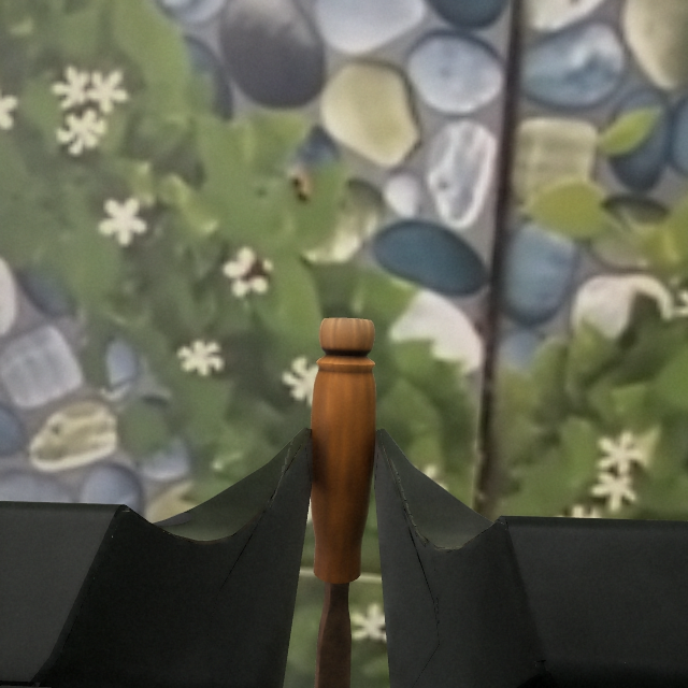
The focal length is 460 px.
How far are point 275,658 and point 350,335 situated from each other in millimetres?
83

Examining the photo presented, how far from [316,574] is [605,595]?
0.436ft

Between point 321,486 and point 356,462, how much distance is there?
0.013 meters

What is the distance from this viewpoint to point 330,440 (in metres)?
0.139

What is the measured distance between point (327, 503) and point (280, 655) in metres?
0.045

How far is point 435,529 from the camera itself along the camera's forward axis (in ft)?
0.230

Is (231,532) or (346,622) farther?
(346,622)

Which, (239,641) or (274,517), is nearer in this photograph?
(239,641)

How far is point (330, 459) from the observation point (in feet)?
0.458

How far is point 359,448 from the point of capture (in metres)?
0.140

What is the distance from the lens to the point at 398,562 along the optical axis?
88 mm

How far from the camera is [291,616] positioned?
116 mm

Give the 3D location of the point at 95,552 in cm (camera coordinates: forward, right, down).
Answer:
(3.2, -1.8, 1.5)

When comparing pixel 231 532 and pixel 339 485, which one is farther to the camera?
pixel 339 485

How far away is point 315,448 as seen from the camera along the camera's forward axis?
0.143m

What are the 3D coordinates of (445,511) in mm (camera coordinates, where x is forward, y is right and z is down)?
(81, 18, 30)

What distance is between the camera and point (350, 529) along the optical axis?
14.2cm

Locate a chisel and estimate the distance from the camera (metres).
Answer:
[340, 475], 0.139 metres
